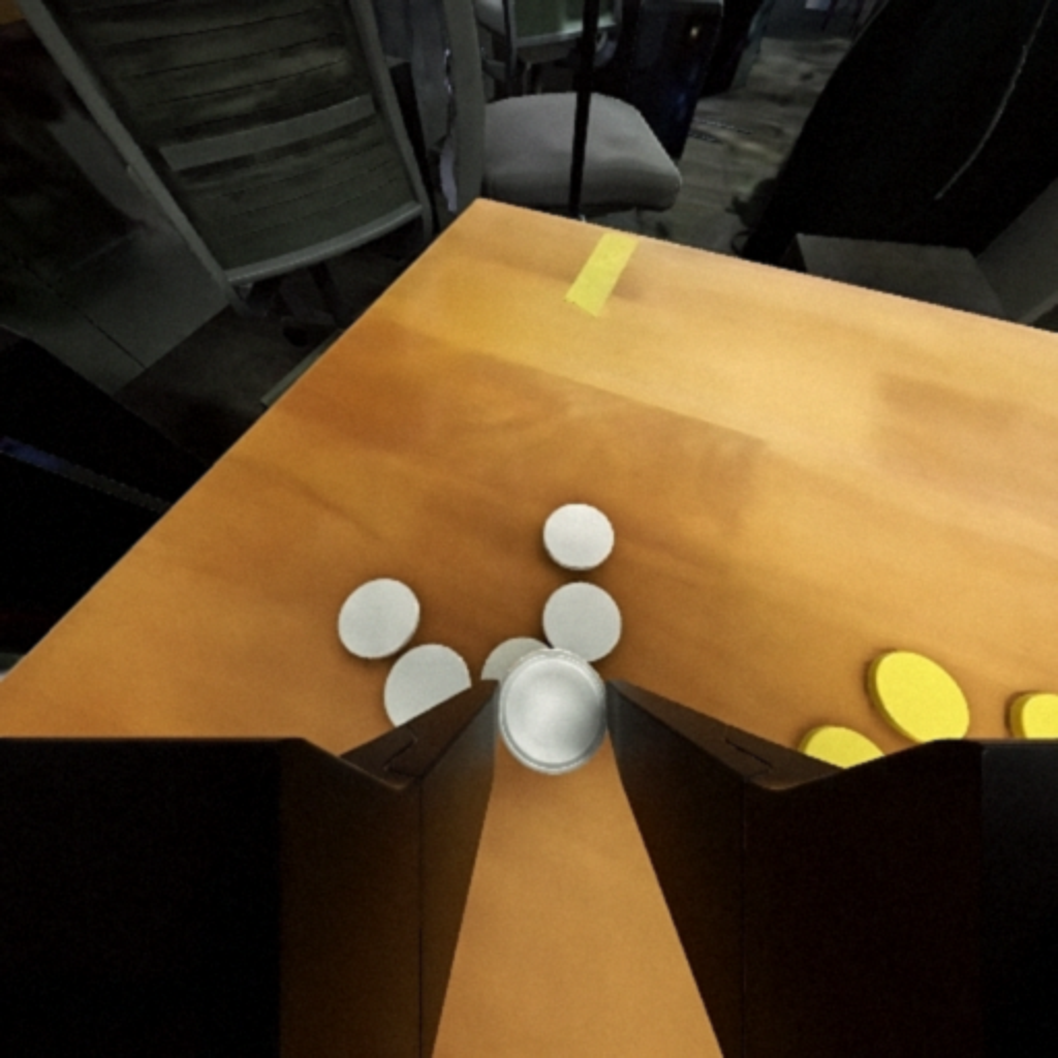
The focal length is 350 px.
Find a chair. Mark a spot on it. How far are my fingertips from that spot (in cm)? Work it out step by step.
Where the fingertips would meet: at (549, 704), depth ≈ 9.0 cm
Chair: at (222, 112), depth ≈ 54.0 cm
Ahead = object depth − fingertip depth = 54.0 − 9.0 = 45.0 cm
Right of the fingertips ≈ -47.5 cm
Down from the fingertips ≈ -68.2 cm
Distance = √(ahead² + right² + down²) = √(45.0² + (-47.5)² + (-68.2)²) = 94.5 cm
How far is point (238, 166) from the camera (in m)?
0.578
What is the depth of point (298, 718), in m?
0.118
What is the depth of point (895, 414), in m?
0.175
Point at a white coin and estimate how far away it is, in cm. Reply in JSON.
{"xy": [534, 701], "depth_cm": 8.8}
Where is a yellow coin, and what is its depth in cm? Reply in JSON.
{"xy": [910, 685], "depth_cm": 12.0}
